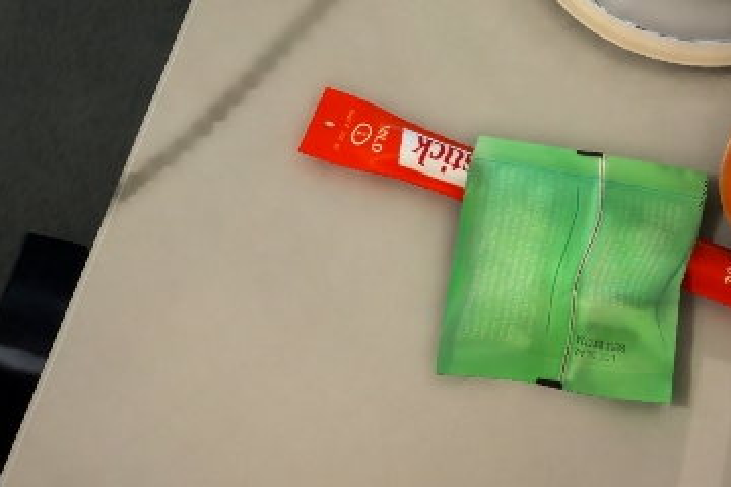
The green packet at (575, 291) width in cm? 8.8 cm
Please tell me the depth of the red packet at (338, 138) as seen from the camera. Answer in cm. 55.8 cm
